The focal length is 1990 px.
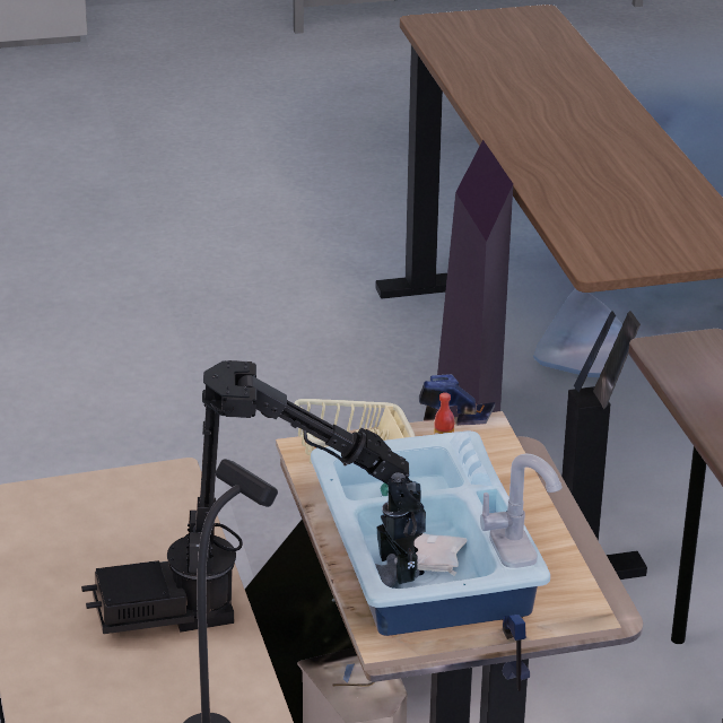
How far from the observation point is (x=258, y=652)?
284.7 cm

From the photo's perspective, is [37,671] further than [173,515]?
No

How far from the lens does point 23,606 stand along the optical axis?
2932 mm

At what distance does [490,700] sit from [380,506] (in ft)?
1.103

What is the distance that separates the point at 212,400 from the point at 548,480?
0.481m

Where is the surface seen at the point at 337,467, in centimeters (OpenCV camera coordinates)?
(-3.8, 16.4, 307.7)

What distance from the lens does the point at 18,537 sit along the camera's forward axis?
121.16 inches

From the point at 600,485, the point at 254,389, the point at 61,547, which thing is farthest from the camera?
the point at 600,485

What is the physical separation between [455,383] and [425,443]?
0.684 ft

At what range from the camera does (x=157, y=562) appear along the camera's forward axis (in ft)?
9.550

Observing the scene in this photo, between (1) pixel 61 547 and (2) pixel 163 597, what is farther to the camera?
(1) pixel 61 547

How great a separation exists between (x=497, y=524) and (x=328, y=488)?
290 mm

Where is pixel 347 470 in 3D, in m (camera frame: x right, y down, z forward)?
(-0.022, 0.169, 3.087)

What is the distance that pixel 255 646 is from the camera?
2.857m

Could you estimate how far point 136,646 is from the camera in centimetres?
285.5

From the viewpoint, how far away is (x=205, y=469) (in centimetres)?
278.8

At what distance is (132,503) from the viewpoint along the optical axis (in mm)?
3158
